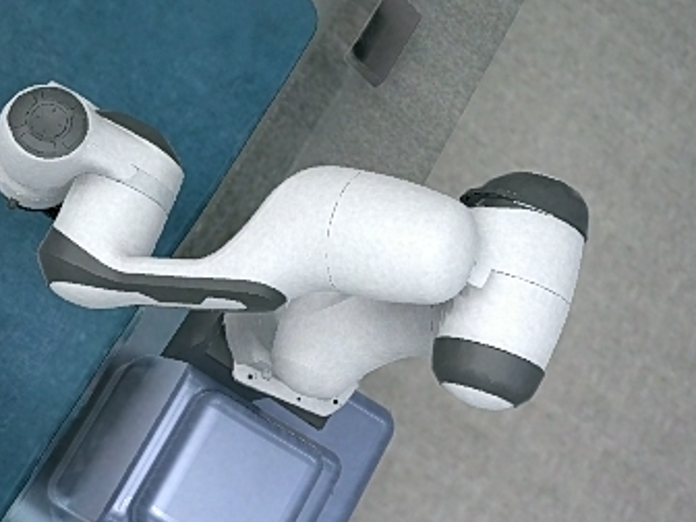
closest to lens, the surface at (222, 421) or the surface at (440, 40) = surface at (222, 421)
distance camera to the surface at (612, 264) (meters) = 2.73
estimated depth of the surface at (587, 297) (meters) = 2.70
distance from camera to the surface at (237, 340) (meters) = 1.55
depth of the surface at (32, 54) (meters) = 1.58
